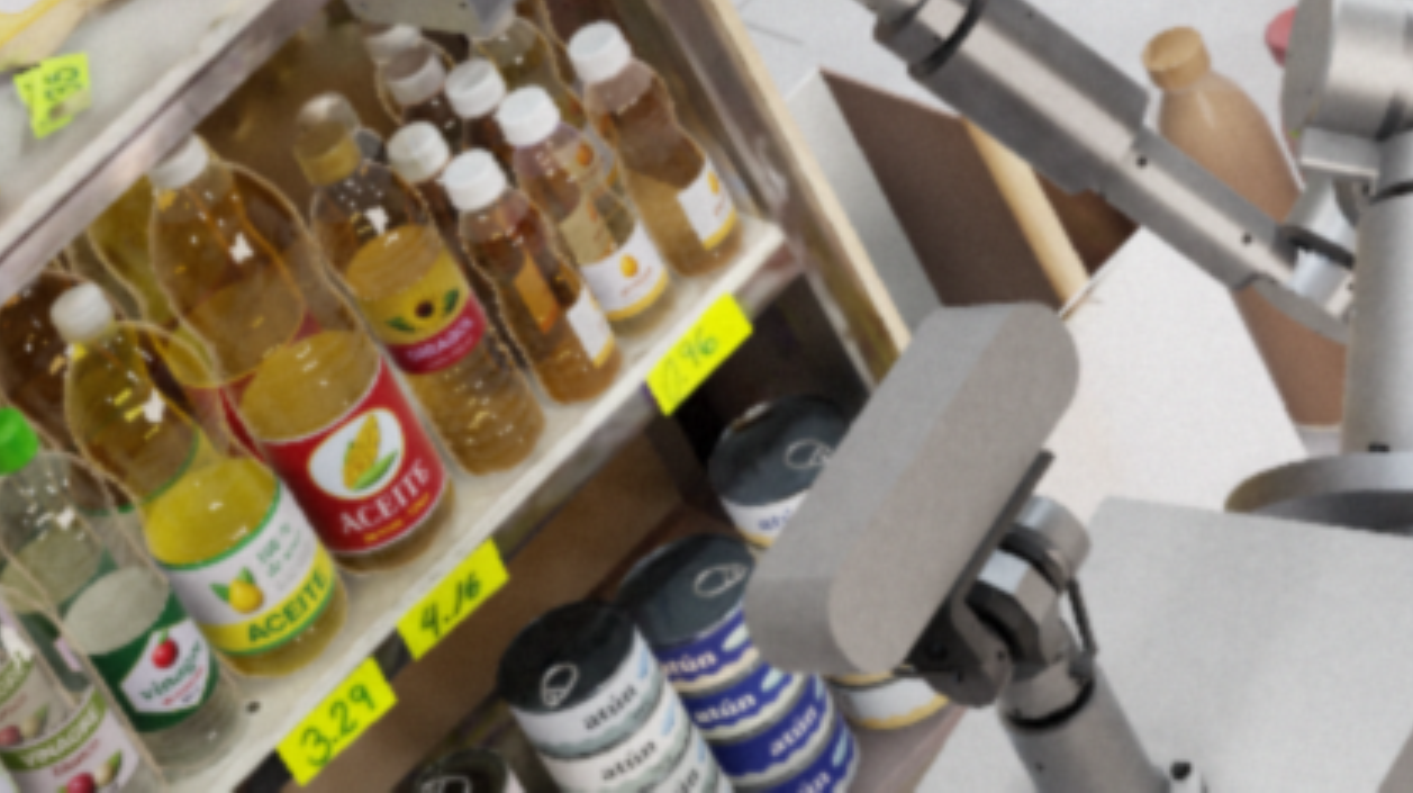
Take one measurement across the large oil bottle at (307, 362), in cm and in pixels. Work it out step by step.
Actual span ≈ 7.8 cm
Opposite edges: (233, 407), (364, 328)
Span in the image = sqrt((364 - 233)^2 + (407 - 328)^2) = 153 px
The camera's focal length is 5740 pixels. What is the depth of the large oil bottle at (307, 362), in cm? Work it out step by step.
Distance = focal length * actual span / span in the image = 5740 * 7.8 / 153 = 292.6 cm
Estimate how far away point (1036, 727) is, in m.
1.984
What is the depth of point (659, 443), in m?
3.478
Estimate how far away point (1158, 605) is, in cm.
210.3
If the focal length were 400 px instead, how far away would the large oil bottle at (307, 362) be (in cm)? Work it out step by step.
Distance = focal length * actual span / span in the image = 400 * 7.8 / 153 = 20.4 cm
